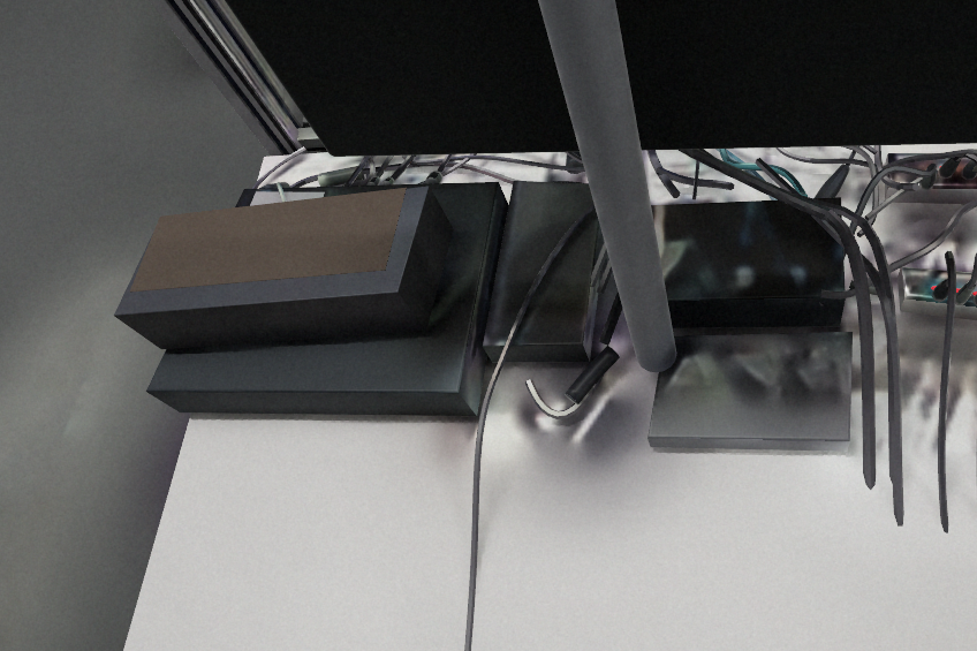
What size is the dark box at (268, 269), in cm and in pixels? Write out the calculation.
Physical span ≈ 25.7 cm
Edge pixels: (131, 279), (445, 257)
Span in the image = √((445 − 131)² + (279 − 257)²) = 315 px
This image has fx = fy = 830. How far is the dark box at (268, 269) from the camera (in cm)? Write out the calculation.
Depth = focal length × physical span / span in the image = 830 × 25.7 / 315 = 67.7 cm
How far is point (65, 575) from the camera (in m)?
1.499
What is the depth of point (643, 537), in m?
0.608
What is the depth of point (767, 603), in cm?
56.9
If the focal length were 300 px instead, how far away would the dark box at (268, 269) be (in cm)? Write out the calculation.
Depth = focal length × physical span / span in the image = 300 × 25.7 / 315 = 24.5 cm
